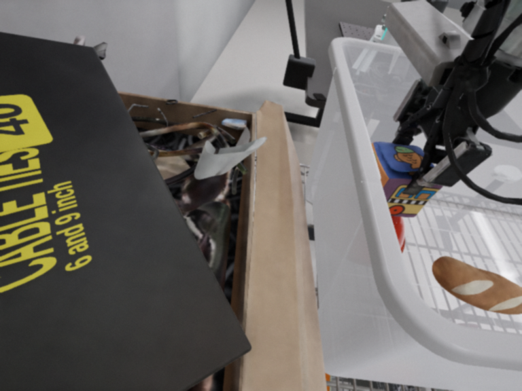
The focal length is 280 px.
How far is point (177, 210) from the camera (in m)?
0.164
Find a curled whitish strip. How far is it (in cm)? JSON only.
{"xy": [212, 165], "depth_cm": 18.5}
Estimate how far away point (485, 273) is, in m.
0.406
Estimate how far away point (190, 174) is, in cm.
21.8
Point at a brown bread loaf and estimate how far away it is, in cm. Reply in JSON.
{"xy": [508, 292], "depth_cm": 38.3}
